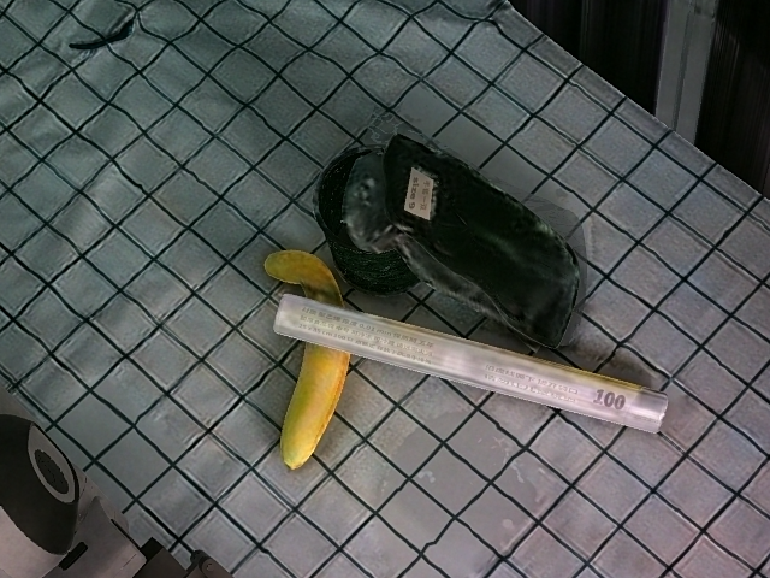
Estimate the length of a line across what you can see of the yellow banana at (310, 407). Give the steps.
Physical size ≈ 3.4 cm
Opposite edges: (289, 402), (332, 414)
Size in the image = √((332 − 289)² + (414 − 402)²) = 45 px
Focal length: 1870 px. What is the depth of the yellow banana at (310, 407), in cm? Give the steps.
Depth = focal length × physical size ÷ size in the image = 1870 × 3.4 ÷ 45 = 141.3 cm
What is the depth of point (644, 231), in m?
1.512
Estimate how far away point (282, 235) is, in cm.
153.2
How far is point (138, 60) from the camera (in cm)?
161.7
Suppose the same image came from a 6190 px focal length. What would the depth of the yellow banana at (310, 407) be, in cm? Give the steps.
Depth = focal length × physical size ÷ size in the image = 6190 × 3.4 ÷ 45 = 467.7 cm
